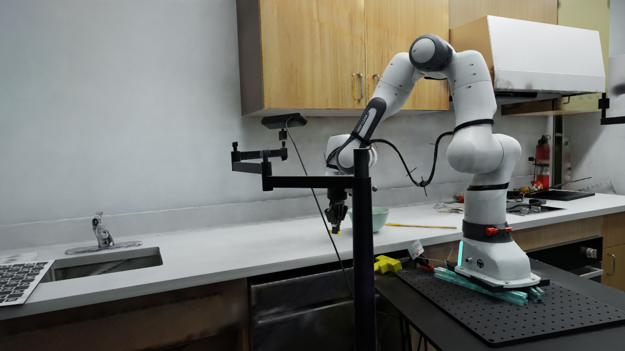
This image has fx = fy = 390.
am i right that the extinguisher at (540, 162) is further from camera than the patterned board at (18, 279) yep
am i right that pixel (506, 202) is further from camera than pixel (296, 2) yep
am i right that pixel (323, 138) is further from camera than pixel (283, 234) yep
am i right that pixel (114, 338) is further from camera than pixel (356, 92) nope
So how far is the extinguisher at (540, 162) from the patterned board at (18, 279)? roughly 2.68 m
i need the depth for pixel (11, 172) roughly 1.41 m
